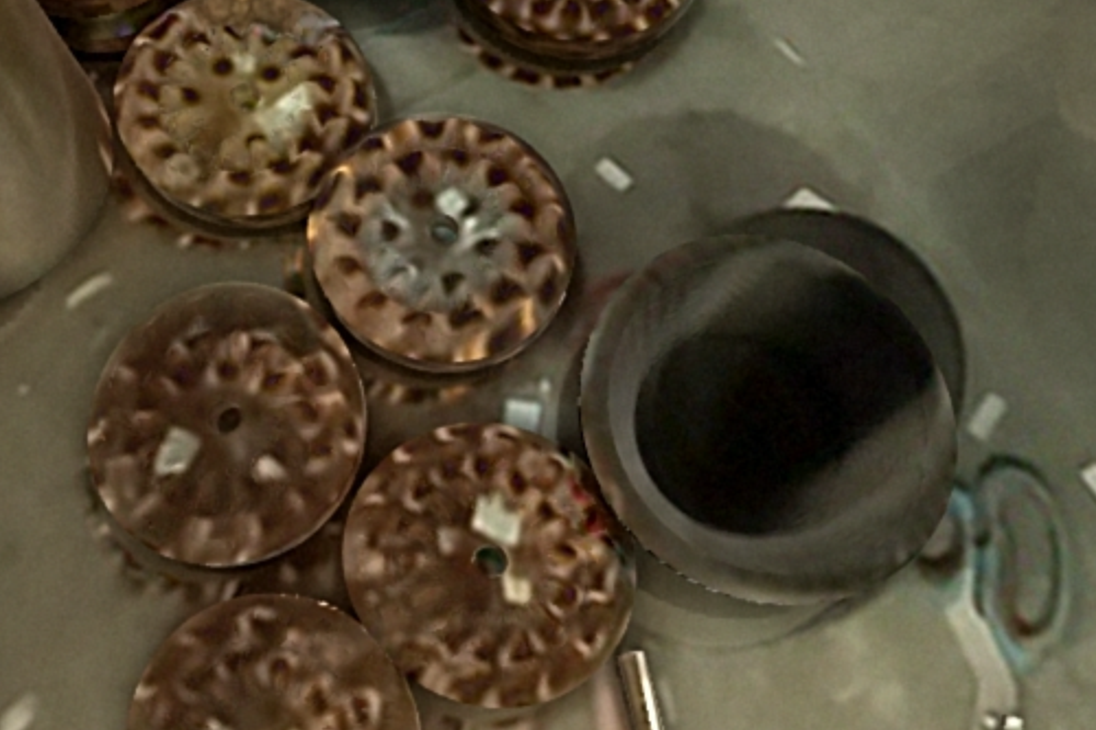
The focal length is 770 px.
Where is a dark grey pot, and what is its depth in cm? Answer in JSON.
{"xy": [834, 395], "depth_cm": 35.9}
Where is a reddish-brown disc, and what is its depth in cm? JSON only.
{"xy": [242, 726], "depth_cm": 31.7}
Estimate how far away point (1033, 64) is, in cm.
41.8
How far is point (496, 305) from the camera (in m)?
0.35
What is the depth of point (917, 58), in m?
0.42
